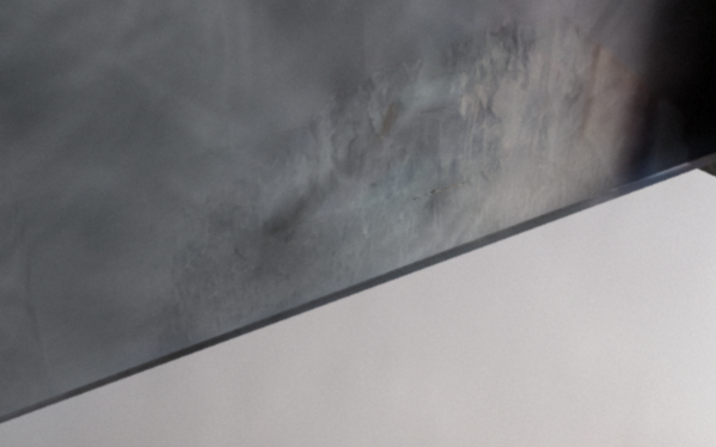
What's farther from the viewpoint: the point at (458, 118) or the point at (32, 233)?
The point at (458, 118).

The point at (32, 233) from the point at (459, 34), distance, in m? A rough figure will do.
About 1.3 metres.

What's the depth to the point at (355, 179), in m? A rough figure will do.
About 2.7 metres.

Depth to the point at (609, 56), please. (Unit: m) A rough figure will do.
About 3.1 metres.

